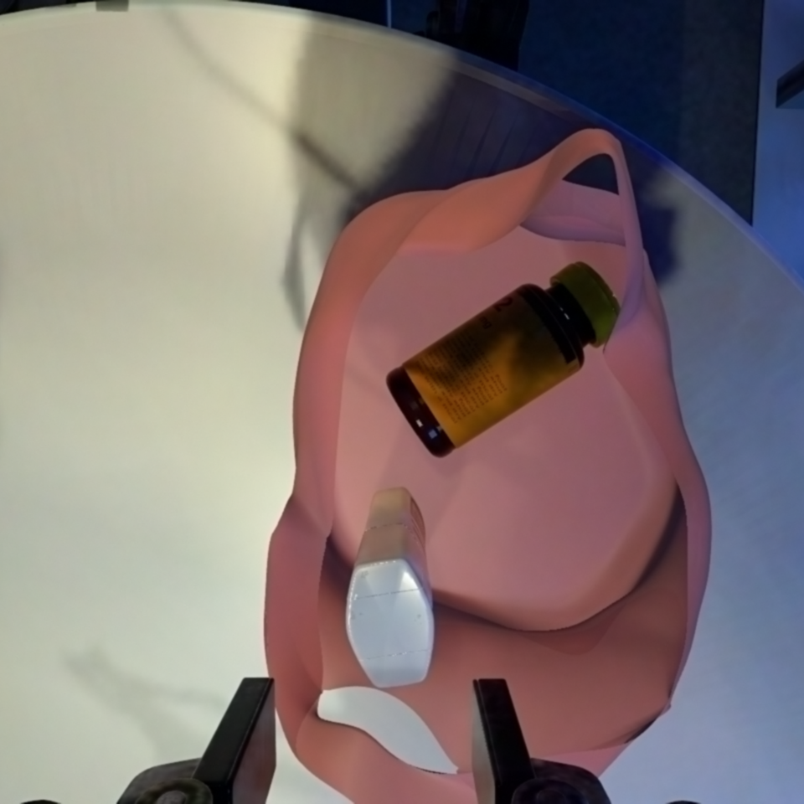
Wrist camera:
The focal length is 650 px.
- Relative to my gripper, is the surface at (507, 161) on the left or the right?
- right
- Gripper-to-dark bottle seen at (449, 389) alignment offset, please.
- 2.8 centimeters right, 6.6 centimeters up
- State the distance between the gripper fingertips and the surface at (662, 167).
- ~29.6 centimeters
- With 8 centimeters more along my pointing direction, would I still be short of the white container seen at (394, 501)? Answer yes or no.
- yes
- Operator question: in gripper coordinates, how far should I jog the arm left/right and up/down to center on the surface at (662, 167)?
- 13.9 centimeters right, 17.5 centimeters up
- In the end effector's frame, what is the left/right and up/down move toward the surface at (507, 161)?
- 6.1 centimeters right, 17.9 centimeters up
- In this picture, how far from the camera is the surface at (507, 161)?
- ~32.9 centimeters
